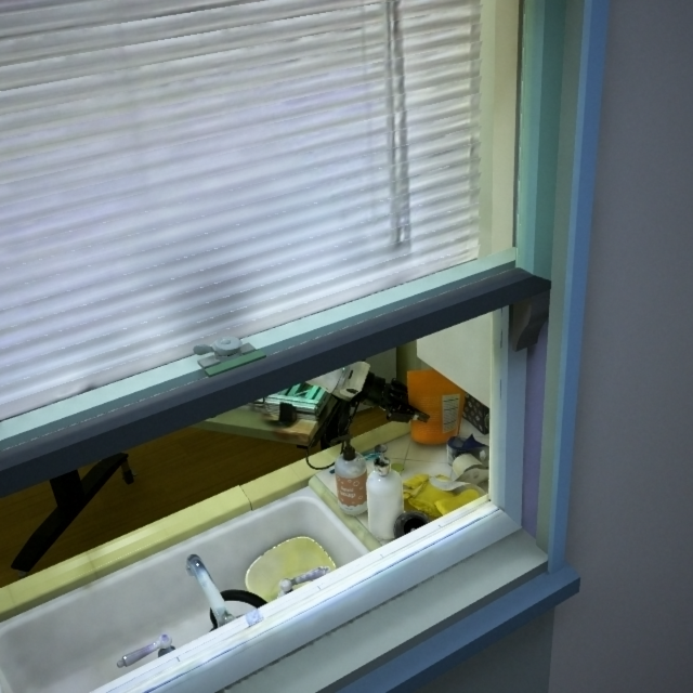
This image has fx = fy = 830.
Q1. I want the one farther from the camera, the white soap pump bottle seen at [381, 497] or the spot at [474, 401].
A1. the spot at [474, 401]

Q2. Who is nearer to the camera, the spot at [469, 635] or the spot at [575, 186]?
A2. the spot at [575, 186]

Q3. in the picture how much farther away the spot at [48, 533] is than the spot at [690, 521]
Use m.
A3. around 1.45m

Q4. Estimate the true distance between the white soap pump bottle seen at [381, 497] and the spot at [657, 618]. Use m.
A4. around 0.55m

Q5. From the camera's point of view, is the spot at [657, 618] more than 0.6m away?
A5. yes

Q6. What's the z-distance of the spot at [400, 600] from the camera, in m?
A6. around 1.20m

